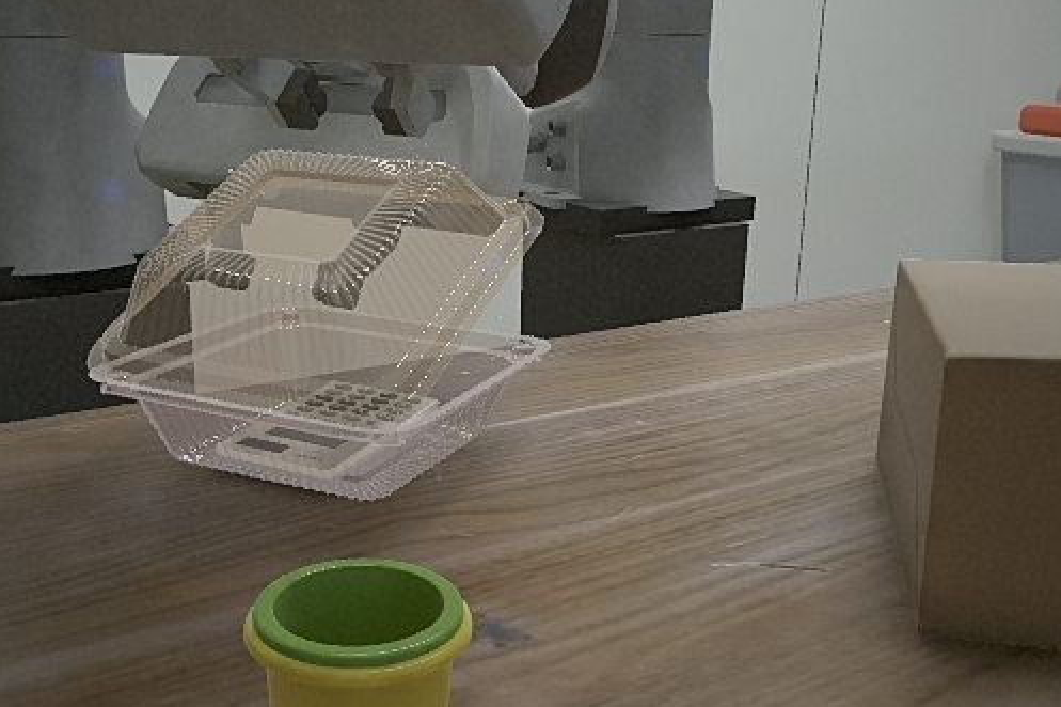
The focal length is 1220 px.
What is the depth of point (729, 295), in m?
1.065
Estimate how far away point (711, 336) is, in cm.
68.9
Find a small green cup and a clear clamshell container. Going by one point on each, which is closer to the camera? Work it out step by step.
Small green cup: at (342, 620), depth: about 31.8 cm
Clear clamshell container: at (265, 308), depth: about 42.9 cm
Depths: 31.8 < 42.9
Closer: small green cup
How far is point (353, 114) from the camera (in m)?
0.567
